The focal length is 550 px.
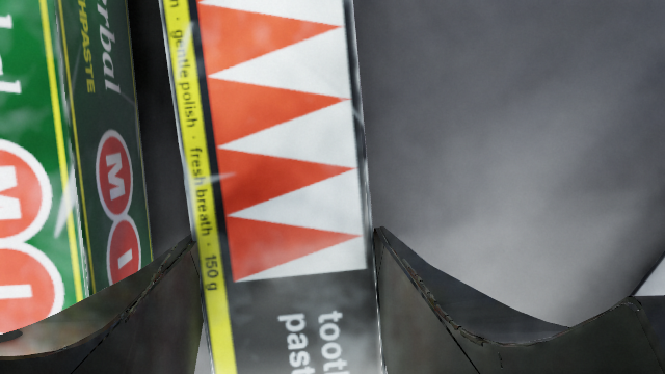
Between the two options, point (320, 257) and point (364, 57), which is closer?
point (320, 257)

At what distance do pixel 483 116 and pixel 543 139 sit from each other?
0.068 ft

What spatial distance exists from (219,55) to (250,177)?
0.030 m

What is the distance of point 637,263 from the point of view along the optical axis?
18.1 centimetres

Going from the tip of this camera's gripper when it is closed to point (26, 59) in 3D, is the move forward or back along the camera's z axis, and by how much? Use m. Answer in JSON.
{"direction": "back", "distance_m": 0.027}

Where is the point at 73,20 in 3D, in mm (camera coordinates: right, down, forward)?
(-60, -38, 126)

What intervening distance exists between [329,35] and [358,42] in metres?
0.041

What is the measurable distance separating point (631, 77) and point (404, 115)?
7.2cm

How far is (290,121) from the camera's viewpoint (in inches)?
5.21

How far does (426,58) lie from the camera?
0.169m

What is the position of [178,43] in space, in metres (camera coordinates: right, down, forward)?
(-0.036, -0.034, 0.129)

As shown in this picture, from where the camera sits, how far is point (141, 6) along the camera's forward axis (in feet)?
0.542

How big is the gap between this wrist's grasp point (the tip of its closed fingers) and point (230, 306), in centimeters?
2.6

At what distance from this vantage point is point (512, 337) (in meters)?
0.068

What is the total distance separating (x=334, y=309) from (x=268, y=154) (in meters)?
0.043

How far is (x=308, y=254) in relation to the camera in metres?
0.137

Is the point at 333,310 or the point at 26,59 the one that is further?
the point at 333,310

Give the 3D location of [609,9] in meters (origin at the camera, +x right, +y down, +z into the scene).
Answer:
(0.085, -0.054, 0.169)

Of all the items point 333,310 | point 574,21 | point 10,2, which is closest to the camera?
point 10,2

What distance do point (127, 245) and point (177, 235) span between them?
2.4cm

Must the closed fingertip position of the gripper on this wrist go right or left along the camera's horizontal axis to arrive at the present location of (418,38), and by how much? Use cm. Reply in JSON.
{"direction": "right", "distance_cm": 3.8}

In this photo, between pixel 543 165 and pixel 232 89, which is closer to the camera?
pixel 232 89

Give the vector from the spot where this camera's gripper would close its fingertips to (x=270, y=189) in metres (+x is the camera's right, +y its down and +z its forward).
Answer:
(-0.004, -0.009, -0.011)

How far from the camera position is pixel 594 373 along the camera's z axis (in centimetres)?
4.2

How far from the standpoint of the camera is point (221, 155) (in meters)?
0.133

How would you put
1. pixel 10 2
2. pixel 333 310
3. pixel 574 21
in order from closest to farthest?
pixel 10 2 < pixel 333 310 < pixel 574 21

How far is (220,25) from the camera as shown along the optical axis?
12.8 centimetres
